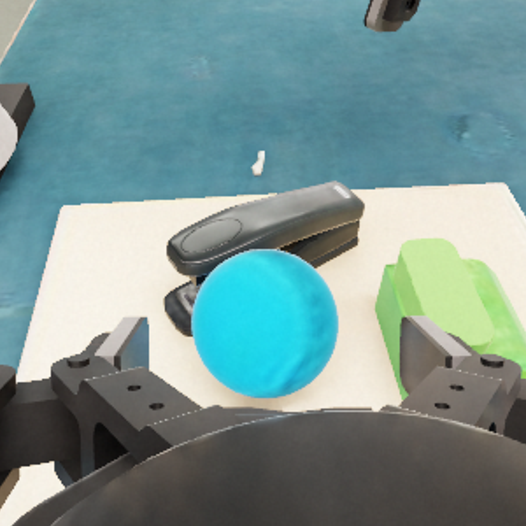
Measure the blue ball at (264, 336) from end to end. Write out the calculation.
Physical span: about 6.4 cm
Edges: (264, 248), (264, 398)
Apparent span = 398 - 248 = 150 px
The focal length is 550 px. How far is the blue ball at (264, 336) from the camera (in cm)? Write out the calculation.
Depth = focal length * physical span / apparent span = 550 * 6.4 / 150 = 23.5 cm
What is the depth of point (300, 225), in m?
0.28
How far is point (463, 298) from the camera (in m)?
0.23
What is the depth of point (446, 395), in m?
0.10
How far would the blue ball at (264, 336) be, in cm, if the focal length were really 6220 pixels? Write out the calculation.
Depth = focal length * physical span / apparent span = 6220 * 6.4 / 150 = 265.4 cm
